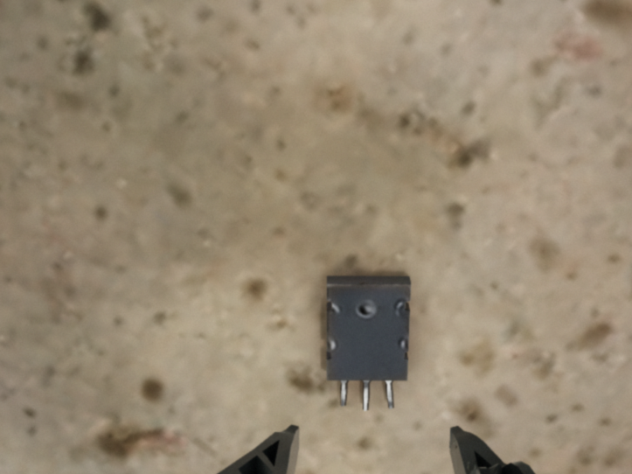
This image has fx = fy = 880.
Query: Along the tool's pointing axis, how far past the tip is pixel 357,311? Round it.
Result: 4 centimetres
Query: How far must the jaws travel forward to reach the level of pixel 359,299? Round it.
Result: 4 centimetres
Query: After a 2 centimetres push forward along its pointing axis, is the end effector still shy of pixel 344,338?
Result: yes
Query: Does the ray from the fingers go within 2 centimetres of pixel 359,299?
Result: yes
